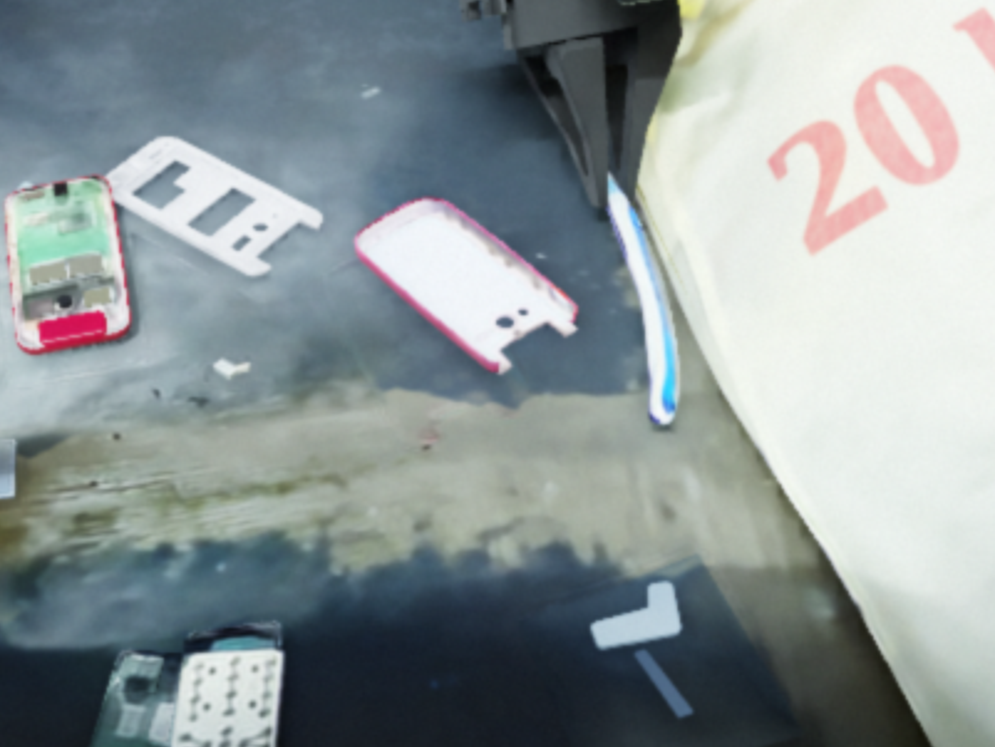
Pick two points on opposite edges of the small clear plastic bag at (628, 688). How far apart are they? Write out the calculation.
Actual span ≈ 7.7 cm
Edges: (558, 715), (751, 643)
Span in the image = √((751 - 558)² + (715 - 643)²) = 206 px
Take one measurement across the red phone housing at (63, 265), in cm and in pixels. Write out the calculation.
Actual span ≈ 5.2 cm
Edges: (10, 273), (123, 256)
Span in the image = √((123 - 10)² + (273 - 256)²) = 114 px
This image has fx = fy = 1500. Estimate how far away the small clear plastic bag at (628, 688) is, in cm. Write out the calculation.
Distance = focal length · actual span / span in the image = 1500 · 7.7 / 206 = 56.1 cm
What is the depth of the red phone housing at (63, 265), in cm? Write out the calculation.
Distance = focal length · actual span / span in the image = 1500 · 5.2 / 114 = 68.4 cm
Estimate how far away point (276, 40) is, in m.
0.793
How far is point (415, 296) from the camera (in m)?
0.671
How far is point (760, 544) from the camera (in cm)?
58.0
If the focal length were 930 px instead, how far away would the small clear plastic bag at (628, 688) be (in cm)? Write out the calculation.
Distance = focal length · actual span / span in the image = 930 · 7.7 / 206 = 34.8 cm
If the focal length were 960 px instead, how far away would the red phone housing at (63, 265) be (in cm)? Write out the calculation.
Distance = focal length · actual span / span in the image = 960 · 5.2 / 114 = 43.8 cm
